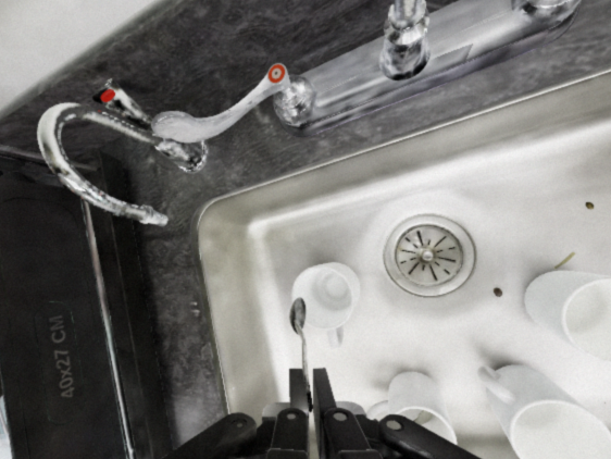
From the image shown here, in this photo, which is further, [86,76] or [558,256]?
[558,256]

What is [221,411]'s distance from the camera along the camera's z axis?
0.307 m

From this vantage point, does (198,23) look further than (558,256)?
No

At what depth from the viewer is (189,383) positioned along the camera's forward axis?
321 mm

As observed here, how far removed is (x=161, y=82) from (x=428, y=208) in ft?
1.184

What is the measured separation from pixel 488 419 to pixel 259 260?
374mm

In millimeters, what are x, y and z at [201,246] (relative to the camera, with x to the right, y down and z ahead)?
(-132, 22, 341)

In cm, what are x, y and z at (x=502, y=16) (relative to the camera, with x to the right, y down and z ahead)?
(15.2, -16.5, 23.2)

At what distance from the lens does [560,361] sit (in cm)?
34.0

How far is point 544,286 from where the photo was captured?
0.314 meters

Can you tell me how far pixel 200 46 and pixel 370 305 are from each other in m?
0.371

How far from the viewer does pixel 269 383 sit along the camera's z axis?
408mm

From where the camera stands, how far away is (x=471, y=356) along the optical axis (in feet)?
1.201

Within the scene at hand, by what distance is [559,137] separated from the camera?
34.5 cm

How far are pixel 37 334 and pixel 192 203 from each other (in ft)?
0.612

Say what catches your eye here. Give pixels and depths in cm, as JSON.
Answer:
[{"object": "white mug", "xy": [516, 395], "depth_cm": 29.1}, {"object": "metal spoon", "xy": [299, 308], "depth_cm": 29.0}, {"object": "faucet handle", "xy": [177, 131], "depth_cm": 22.2}, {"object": "small faucet", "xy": [197, 152], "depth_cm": 31.3}, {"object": "sink drain strainer", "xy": [420, 256], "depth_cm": 41.4}, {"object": "black container", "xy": [83, 445], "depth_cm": 22.6}]

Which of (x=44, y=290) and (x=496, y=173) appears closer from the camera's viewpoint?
(x=44, y=290)

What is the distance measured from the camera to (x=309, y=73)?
27.7 cm
